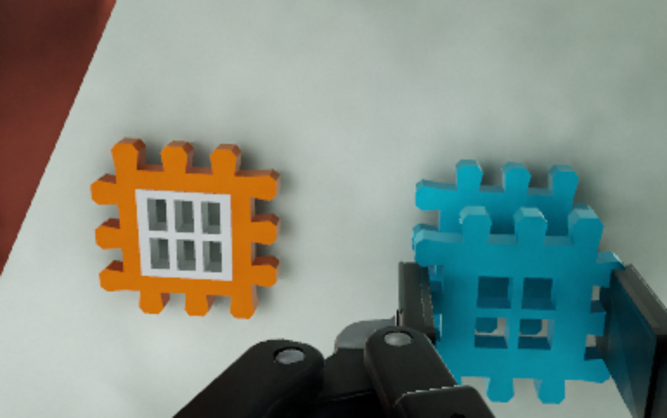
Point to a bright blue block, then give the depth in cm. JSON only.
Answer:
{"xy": [459, 262], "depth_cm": 15.7}

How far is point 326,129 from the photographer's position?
0.606 ft

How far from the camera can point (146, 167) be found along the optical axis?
0.621ft

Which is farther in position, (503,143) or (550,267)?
(503,143)

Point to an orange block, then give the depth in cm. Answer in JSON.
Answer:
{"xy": [184, 179], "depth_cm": 18.6}

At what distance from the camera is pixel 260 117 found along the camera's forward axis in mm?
185

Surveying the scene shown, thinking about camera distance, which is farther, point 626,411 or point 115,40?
point 626,411

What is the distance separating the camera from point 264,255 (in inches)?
7.80

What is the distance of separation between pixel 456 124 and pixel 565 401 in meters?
0.092

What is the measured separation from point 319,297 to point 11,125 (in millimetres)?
93

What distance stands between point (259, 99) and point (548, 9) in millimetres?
76

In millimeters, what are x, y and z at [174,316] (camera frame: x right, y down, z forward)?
(-45, 31, 207)

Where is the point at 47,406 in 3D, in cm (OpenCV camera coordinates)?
(-8.6, 6.0, 22.0)

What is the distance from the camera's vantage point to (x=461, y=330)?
0.162 m

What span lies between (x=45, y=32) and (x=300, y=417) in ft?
0.407

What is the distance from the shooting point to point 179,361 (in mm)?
211

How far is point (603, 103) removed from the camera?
17.6 centimetres

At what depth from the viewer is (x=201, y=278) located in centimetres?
19.4
